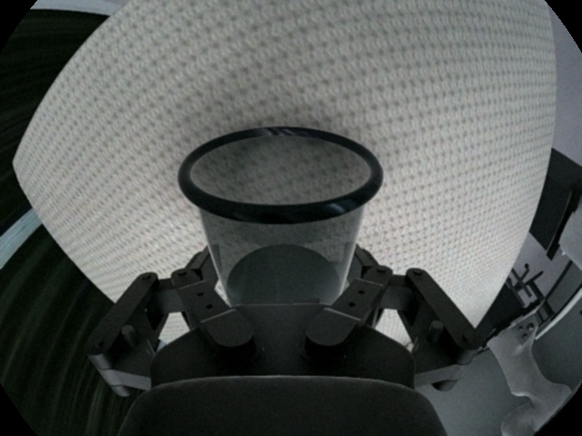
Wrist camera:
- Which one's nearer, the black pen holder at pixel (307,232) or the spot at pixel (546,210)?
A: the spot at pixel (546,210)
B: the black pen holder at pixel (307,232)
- B
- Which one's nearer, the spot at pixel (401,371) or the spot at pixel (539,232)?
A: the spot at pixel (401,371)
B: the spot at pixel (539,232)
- A
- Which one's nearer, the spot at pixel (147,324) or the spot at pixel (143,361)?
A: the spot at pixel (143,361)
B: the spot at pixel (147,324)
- A
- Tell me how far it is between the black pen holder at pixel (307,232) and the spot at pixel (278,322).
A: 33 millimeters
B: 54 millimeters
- A
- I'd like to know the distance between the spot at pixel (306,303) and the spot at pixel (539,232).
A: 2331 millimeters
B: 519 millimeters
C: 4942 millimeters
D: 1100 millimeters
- B
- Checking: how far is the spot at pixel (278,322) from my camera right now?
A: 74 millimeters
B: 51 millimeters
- A
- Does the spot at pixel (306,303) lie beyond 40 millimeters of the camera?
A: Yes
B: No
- A
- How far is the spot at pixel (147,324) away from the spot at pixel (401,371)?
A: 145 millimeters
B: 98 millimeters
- B
